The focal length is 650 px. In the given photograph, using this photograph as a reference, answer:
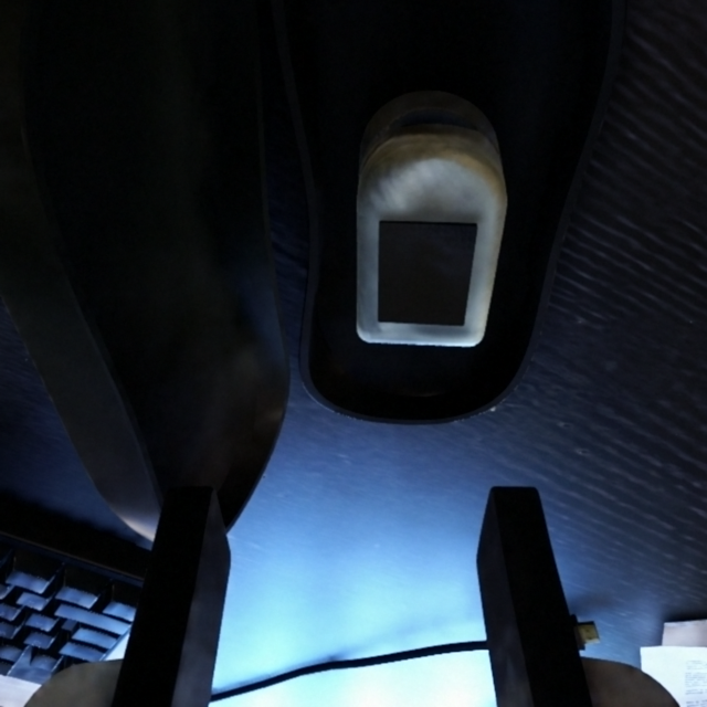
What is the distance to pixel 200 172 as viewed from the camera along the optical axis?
156 mm

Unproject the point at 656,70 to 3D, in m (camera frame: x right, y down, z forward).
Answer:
(0.074, -0.069, 0.157)

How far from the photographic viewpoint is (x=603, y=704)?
0.255 ft

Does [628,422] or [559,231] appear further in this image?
[628,422]

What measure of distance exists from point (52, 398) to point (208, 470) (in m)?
0.079

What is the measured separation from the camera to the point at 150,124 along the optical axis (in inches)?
5.33

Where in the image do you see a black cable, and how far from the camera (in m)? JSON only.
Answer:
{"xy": [349, 663], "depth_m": 0.426}

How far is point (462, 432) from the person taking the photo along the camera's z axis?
0.851 feet

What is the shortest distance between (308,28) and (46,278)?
0.089m

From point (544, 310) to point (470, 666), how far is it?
0.334 m

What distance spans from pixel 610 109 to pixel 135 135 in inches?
4.57

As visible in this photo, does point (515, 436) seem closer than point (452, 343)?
No

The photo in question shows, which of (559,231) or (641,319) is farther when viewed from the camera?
(641,319)

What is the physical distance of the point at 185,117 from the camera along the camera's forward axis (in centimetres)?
14.4

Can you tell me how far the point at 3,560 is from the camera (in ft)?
1.003

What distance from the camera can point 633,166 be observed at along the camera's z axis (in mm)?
175

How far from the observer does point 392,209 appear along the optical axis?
0.485ft

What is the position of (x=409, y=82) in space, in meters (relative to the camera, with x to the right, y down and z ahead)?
(0.014, -0.067, 0.160)
